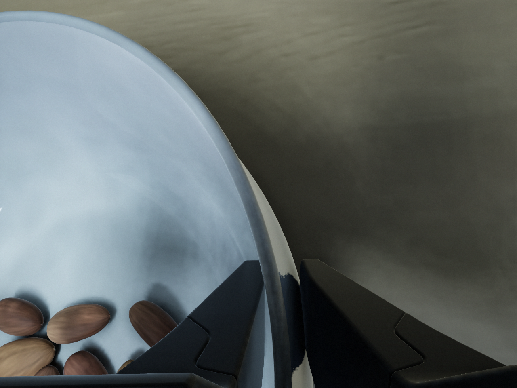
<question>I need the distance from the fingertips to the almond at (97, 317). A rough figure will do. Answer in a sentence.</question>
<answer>The almond at (97, 317) is 7 cm away.</answer>
